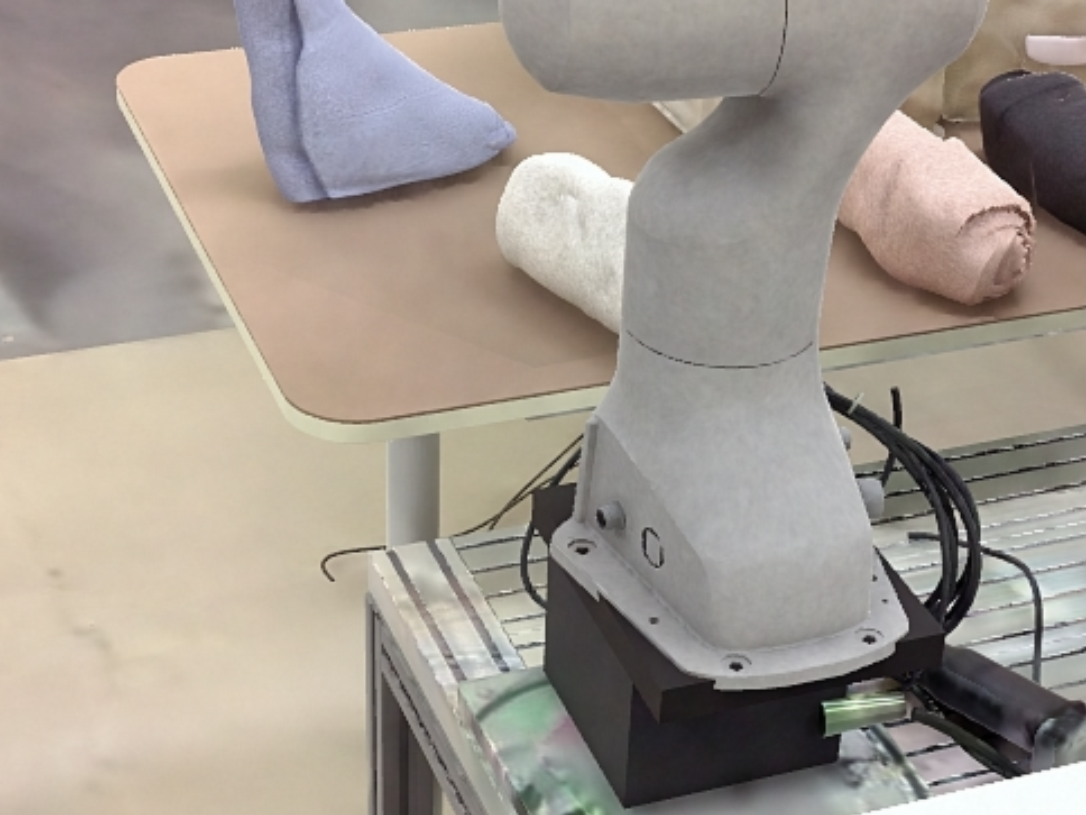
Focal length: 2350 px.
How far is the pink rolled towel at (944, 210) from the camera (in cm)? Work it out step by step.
Actual size ≈ 10.2 cm
Edges: (888, 272), (985, 166)
Size in the image = √((985 − 888)² + (272 − 166)²) = 144 px
Depth = focal length × actual size / size in the image = 2350 × 10.2 / 144 = 166.5 cm
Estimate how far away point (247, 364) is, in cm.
329.6
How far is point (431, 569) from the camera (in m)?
1.608
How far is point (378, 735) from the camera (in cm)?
167.9
